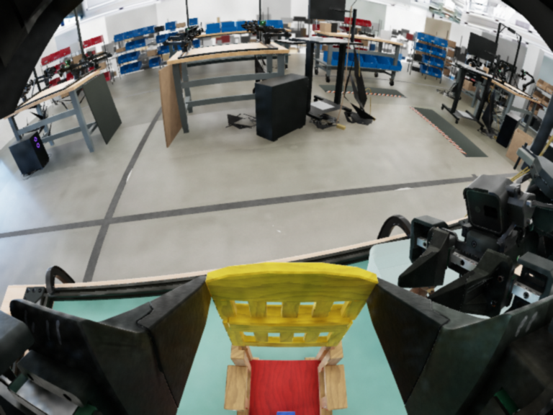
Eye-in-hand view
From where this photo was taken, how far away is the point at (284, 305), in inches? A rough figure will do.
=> 4
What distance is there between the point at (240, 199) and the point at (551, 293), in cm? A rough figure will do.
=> 181
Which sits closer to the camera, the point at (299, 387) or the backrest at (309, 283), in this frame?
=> backrest at (309, 283)
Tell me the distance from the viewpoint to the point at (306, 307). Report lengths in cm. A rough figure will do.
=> 12
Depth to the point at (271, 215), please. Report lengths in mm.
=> 1742
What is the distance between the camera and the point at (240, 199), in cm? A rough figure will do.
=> 186
